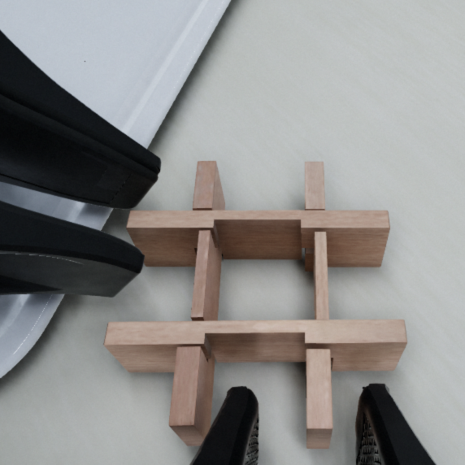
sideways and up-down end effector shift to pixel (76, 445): Left: 60 mm and down: 16 mm.
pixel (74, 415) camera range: 146 mm.
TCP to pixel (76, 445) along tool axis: 8 mm.
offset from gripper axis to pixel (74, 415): Left: 62 mm and down: 12 mm.
